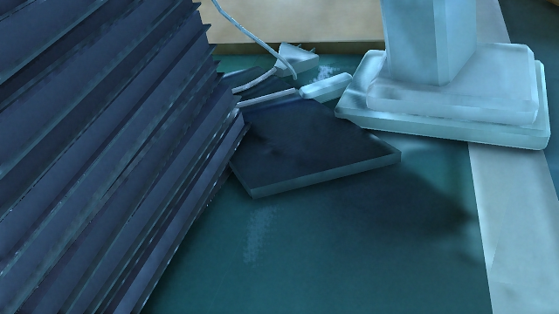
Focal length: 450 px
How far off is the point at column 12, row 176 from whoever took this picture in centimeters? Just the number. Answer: 14.8
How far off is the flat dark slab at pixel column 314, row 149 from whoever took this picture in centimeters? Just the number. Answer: 28.1
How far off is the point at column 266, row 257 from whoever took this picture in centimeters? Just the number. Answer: 22.7
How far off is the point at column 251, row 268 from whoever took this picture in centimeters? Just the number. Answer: 22.2
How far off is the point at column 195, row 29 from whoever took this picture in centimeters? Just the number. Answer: 26.2
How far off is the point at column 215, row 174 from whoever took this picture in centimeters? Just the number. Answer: 26.7
